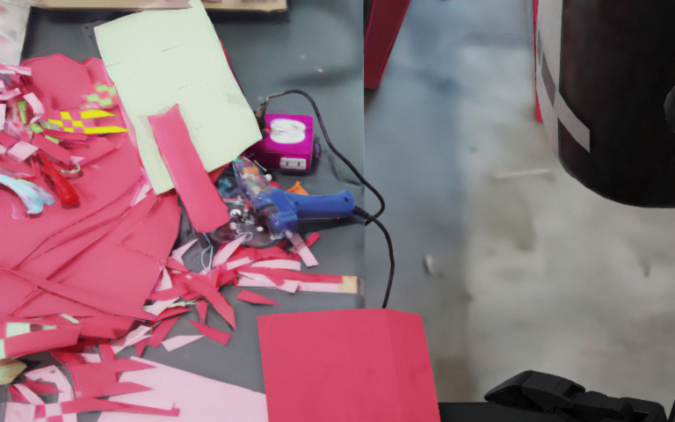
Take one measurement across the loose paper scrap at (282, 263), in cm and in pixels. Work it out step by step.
Actual size: about 4.6 cm
Opposite edges: (255, 262), (300, 265)
Size in pixels = sqrt((300 - 255)^2 + (265 - 262)^2) = 45 px
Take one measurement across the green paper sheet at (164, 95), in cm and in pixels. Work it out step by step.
Actual size: about 12.6 cm
Opposite edges: (125, 111), (230, 70)
Size in pixels = sqrt((230 - 125)^2 + (111 - 70)^2) = 113 px
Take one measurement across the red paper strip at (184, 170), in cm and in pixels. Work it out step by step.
Actual size: about 3.8 cm
Opposite edges: (170, 178), (202, 162)
Size in pixels = sqrt((202 - 170)^2 + (178 - 162)^2) = 36 px
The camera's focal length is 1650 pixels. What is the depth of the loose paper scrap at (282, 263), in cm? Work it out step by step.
Distance = focal length * actual size / size in pixels = 1650 * 4.6 / 45 = 168.7 cm
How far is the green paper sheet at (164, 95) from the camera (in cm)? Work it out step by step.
Distance = focal length * actual size / size in pixels = 1650 * 12.6 / 113 = 184.0 cm
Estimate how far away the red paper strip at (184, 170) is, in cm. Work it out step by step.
Distance = focal length * actual size / size in pixels = 1650 * 3.8 / 36 = 174.2 cm
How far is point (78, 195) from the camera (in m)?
1.736
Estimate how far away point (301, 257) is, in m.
1.707
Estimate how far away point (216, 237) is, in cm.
171.6
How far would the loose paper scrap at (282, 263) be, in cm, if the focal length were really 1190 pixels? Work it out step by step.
Distance = focal length * actual size / size in pixels = 1190 * 4.6 / 45 = 121.6 cm
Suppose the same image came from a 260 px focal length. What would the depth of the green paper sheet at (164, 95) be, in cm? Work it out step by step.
Distance = focal length * actual size / size in pixels = 260 * 12.6 / 113 = 29.0 cm
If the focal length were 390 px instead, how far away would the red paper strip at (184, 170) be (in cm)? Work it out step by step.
Distance = focal length * actual size / size in pixels = 390 * 3.8 / 36 = 41.2 cm
